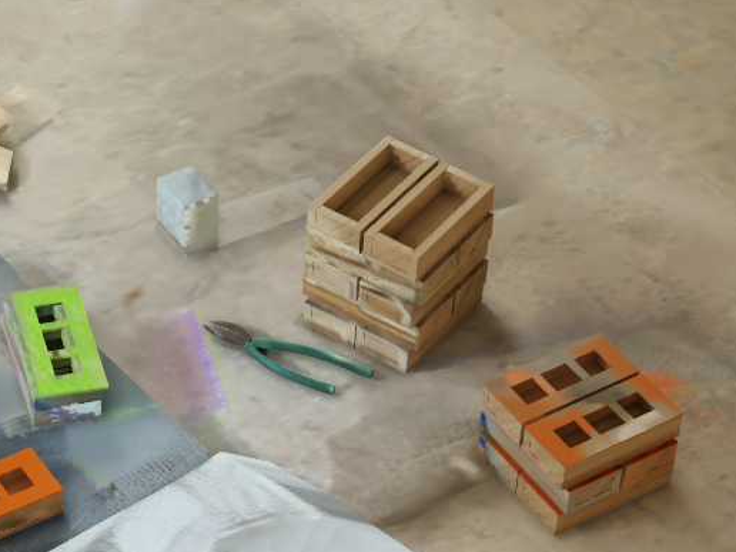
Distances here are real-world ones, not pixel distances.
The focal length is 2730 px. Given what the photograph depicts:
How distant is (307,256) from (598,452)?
48.9 cm

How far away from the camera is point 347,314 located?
3.534 meters

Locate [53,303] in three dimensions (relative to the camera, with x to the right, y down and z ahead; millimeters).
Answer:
(-398, 34, 3453)

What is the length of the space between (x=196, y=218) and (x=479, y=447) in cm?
52.1

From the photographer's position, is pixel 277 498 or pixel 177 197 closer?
pixel 277 498

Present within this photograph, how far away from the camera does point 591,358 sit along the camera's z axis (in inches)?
134.65

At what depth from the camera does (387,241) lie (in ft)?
11.172

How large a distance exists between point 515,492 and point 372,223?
384 mm

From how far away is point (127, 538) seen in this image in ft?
10.593

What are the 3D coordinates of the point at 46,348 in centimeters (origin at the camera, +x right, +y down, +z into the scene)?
(-40.0, 9.0, 339.0)

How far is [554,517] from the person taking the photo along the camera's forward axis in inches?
130.08

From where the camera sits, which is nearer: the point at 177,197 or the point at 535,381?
the point at 535,381

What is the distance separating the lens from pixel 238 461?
3.331 m

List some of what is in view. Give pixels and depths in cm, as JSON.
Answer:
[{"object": "green face plate", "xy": [72, 381], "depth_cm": 334.9}, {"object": "green handled pliers", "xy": [234, 334], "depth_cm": 353.6}, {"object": "orange box", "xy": [588, 451], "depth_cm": 326.2}, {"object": "wooden box", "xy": [447, 267], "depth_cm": 345.8}]

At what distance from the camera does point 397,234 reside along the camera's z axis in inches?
136.36

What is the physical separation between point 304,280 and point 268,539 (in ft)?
1.391

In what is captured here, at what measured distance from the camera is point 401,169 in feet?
11.685
